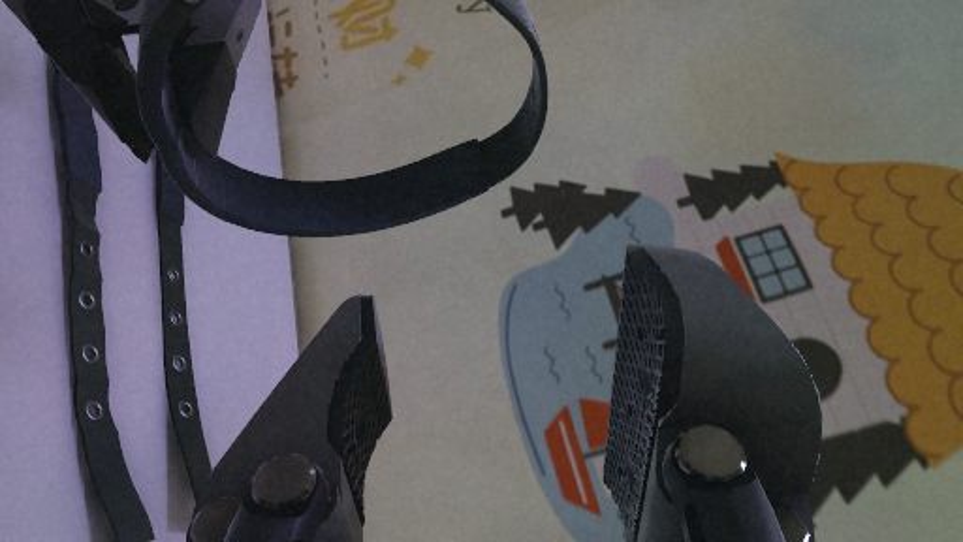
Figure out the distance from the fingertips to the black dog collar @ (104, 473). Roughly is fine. 0.25 m.
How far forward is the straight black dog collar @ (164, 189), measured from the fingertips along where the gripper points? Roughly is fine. 0.24 m.
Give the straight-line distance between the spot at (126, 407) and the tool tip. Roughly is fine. 0.27 m.
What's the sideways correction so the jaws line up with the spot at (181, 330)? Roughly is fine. 0.18 m left.
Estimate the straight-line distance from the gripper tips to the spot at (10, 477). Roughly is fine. 0.24 m.
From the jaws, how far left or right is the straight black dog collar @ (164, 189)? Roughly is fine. 0.20 m left.
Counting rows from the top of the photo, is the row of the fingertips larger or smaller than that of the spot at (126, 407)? Smaller.
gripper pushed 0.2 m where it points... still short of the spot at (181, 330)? Nope.
